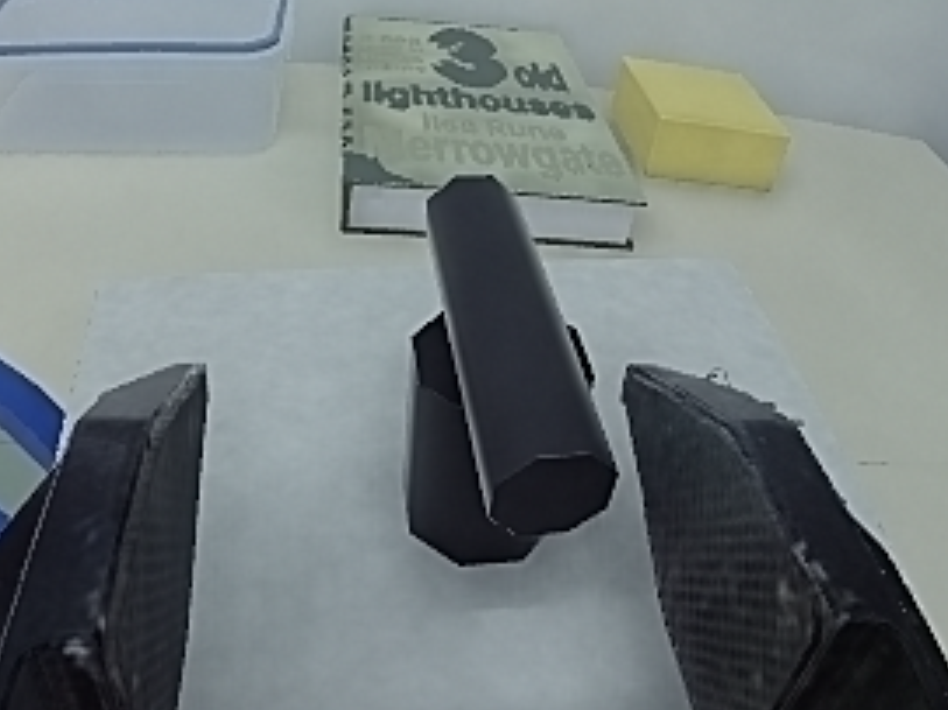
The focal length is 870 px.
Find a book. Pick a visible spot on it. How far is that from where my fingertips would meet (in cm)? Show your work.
Where the fingertips would meet: at (422, 379), depth ≈ 10.8 cm
Book: at (484, 96), depth ≈ 53.1 cm
Ahead = object depth - fingertip depth = 53.1 - 10.8 = 42.3 cm
Right of the fingertips ≈ 6.2 cm
Down from the fingertips ≈ -17.2 cm
Straight-line distance = √(ahead² + right² + down²) = √(42.3² + 6.2² + (-17.2)²) = 46.1 cm
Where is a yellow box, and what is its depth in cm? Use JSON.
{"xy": [704, 113], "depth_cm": 52.3}
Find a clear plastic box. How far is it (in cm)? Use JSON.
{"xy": [162, 29], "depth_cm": 48.4}
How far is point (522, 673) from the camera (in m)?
0.107
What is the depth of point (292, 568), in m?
0.119
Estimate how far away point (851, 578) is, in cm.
6.0
